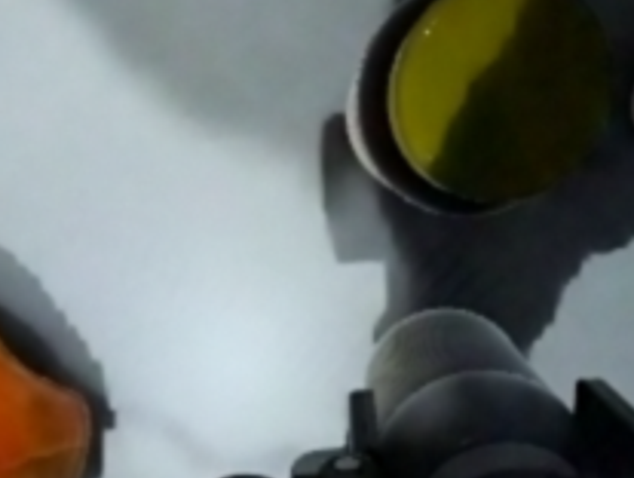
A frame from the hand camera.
<question>The surface at 601,467 from the surface at 96,124, distance?
a) 43 centimetres
b) 29 centimetres
c) 19 centimetres
d) 66 centimetres</question>
<answer>c</answer>
<question>The surface at 617,117 from the surface at 433,194, distance?
a) 6 centimetres
b) 12 centimetres</question>
<answer>b</answer>
<question>The surface at 571,56 from the surface at 19,219, distance?
a) 19 centimetres
b) 10 centimetres</question>
<answer>a</answer>
<question>i need the depth for the surface at 549,10
a) 3 centimetres
b) 2 centimetres
c) 6 centimetres
d) 11 centimetres</question>
<answer>d</answer>
<question>How far from the camera would you say the surface at 617,117 is?
a) 22 centimetres
b) 10 centimetres</question>
<answer>a</answer>
